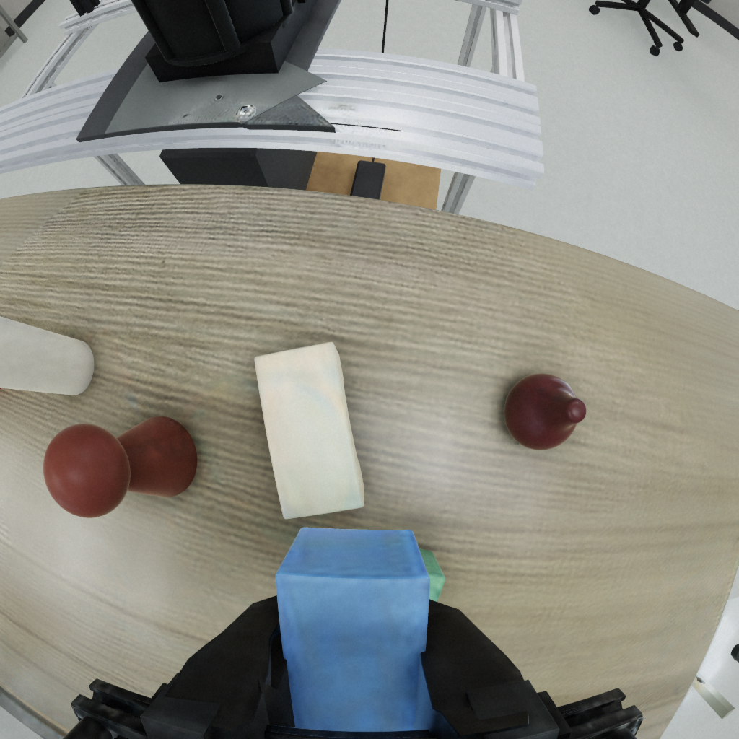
Operator: what depth is the pale cylinder at 24,363 at
Use mm. Leave out the unit.
Robot: 113
Operator: Tell me which of the spot at pixel 219,10 and the spot at pixel 397,532 sits nearer to the lens.
Robot: spot at pixel 397,532
Operator: closest to cam between the spot at pixel 462,252 and the cream block at 299,433?
Robot: cream block at 299,433
Operator: The spot at pixel 32,610 — depth? Use mm. Leave out the unit.
Robot: 144
